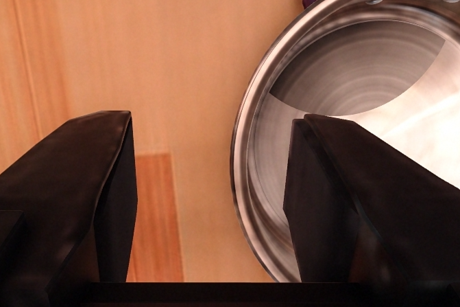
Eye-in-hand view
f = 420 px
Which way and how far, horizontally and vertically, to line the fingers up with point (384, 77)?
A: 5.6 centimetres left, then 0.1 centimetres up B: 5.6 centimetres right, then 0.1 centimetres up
B
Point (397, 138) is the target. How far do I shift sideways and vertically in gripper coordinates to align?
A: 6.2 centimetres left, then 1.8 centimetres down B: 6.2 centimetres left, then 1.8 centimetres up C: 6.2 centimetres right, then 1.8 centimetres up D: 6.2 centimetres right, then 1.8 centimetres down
D
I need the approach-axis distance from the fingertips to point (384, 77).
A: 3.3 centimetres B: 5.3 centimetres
B
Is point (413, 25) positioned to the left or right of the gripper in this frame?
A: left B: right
B
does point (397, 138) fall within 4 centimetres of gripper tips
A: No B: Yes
A
